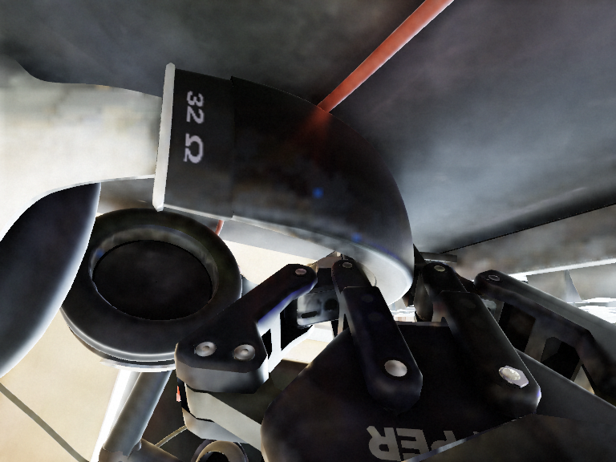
If you measured from the camera, would point [305, 54] or the power cable located at [50, 431] be closer? Tell me briefly.
Point [305, 54] is nearer the lens.

If you measured from the camera, would the mouse cable located at [396, 37] or point [508, 331] be closer? Tell me briefly.
The mouse cable located at [396, 37] is nearer the lens.

If you measured from the camera, would point [75, 127] or point [589, 145] be closer? Tell me briefly.
Point [75, 127] is nearer the lens.

If you measured from the camera, would point [604, 407] or point [613, 181] be closer? Tell me briefly.
Point [604, 407] is nearer the lens.

Compute the norm of the vector from the mouse cable located at [396, 37] to the power cable located at [50, 431]. Measure in cm. Tell me briefly.
Roughly 55.8 cm.

Is point [531, 149] in excess of 22 cm from the lens? (yes/no)
no

Estimate the distance that separates point [508, 331] and point [75, 127]. Measure in cm. Tell me briefly.
Around 14.8 cm.

